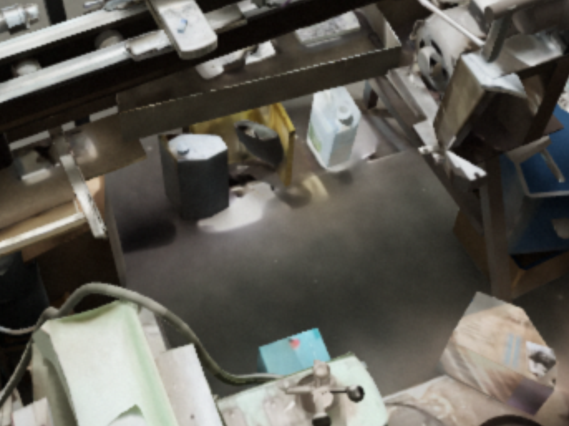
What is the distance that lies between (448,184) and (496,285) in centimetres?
32.6

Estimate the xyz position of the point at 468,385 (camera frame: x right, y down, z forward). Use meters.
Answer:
(0.510, 0.476, 2.571)

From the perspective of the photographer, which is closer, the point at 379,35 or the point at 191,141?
the point at 379,35

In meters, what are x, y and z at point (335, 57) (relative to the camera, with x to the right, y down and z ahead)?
(0.117, -0.353, 1.972)

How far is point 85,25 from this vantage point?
1734mm

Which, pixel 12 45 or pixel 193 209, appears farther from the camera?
pixel 193 209

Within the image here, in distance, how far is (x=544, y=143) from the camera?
2.133 meters

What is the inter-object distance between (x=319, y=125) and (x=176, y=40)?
3.969 feet

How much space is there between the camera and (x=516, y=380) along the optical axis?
241.1 cm

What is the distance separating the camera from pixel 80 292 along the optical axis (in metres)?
1.525

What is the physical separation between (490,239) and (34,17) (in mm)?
1382

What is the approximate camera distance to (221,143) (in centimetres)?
254.8

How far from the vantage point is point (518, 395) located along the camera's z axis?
247.5 cm

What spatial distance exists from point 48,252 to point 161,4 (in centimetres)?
75.7

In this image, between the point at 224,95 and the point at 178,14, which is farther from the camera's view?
the point at 224,95

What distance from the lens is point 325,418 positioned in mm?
1483

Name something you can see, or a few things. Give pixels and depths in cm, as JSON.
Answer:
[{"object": "grey canister", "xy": [203, 196], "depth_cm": 270.1}, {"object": "grey hose", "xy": [201, 353], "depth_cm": 156.6}, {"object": "white plastic jug", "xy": [329, 148], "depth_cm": 282.3}]

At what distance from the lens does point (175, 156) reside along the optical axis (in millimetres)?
2523
